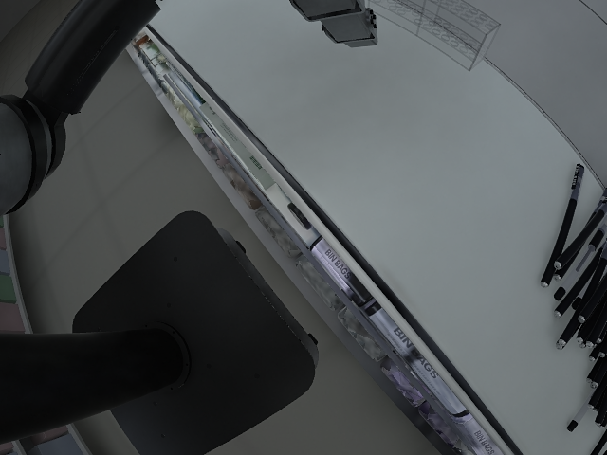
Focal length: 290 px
- camera range to the black pen at pixel 593,265 (cm): 17
- d(the black pen at pixel 593,265, point 176,432) (cm): 90
- viewer distance to point 303,339 (cm): 79
- point 99,393 distance from lens (cm): 33
